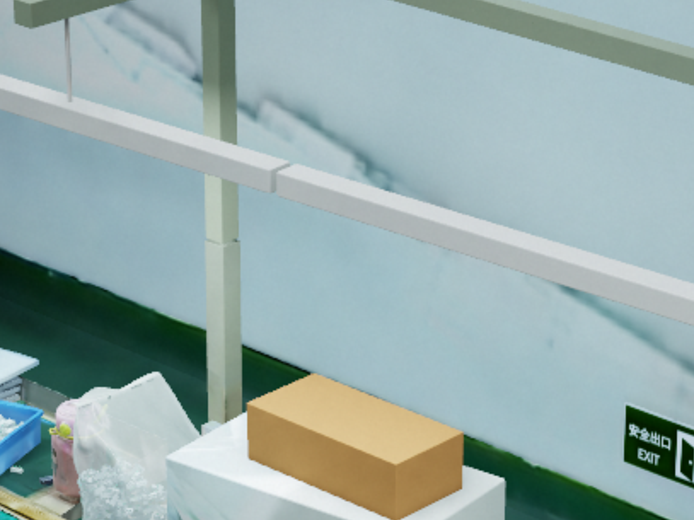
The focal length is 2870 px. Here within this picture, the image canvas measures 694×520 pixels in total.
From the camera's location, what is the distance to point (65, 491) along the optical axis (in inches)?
187.70

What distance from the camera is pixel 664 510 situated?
19.819ft

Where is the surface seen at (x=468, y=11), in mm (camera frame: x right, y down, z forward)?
(178, -365, 4218)

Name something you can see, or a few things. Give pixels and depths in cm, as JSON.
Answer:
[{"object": "white foam sheet", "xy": [9, 369], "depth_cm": 506.9}, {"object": "carton", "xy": [318, 449], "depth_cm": 443.1}]

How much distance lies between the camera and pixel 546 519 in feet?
20.63

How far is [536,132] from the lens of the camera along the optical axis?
599.4cm

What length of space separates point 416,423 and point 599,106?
61.79 inches

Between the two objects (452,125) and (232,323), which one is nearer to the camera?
(232,323)

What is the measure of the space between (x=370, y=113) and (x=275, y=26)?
32.2cm

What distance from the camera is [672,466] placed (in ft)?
19.62

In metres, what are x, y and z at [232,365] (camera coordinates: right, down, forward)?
(-0.192, 0.178, 4.843)

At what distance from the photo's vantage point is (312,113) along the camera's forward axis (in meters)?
6.45

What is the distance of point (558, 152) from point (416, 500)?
1.73m

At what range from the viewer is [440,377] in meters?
6.40

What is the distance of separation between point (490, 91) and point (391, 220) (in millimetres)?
2051

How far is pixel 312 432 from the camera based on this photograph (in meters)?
4.43
